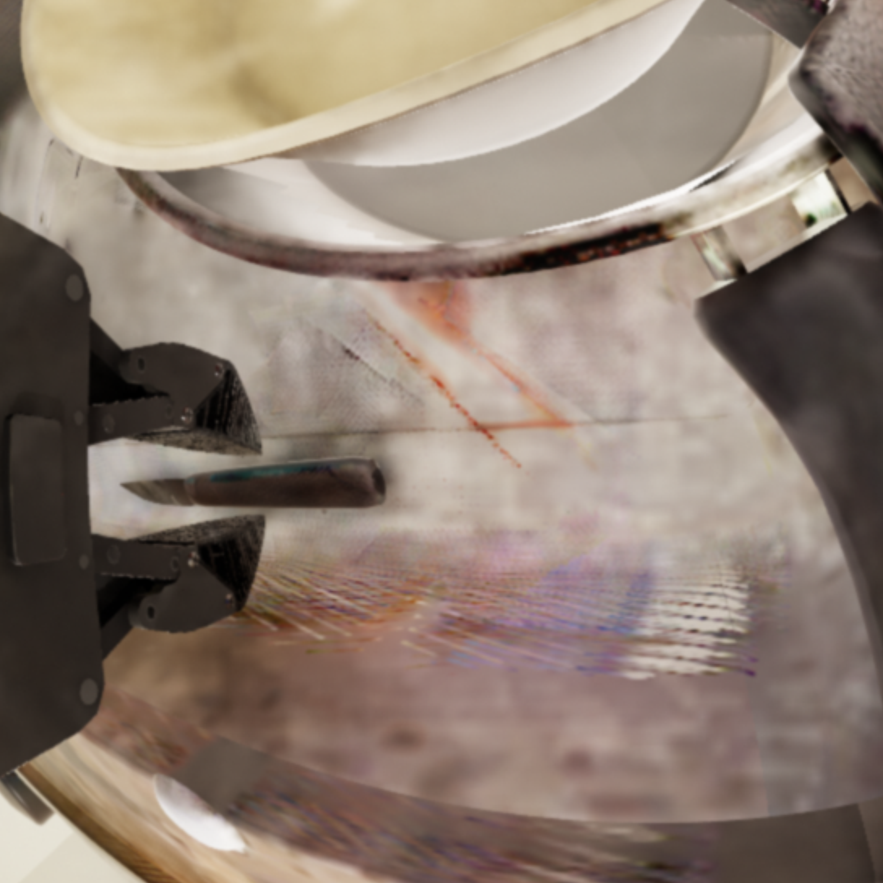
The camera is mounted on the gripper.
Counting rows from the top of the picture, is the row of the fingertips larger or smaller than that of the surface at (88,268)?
The row number is larger for the fingertips.

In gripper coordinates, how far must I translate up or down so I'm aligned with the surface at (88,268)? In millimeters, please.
The TCP, moving up or down in the gripper frame to center on the surface at (88,268), needs to go 118mm up.

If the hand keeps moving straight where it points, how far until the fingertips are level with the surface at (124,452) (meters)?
Approximately 0.048m.

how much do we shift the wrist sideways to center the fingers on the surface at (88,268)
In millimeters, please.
Roughly 126mm to the left for the surface at (88,268).

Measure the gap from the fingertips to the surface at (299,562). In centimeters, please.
Around 3.8cm to the surface at (299,562).

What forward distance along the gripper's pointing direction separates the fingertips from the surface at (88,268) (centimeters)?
About 1.4cm, forward only.

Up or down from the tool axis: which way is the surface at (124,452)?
In the gripper's frame, the vertical direction toward the surface at (124,452) is up.

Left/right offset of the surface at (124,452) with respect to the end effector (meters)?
0.111m to the left, approximately.

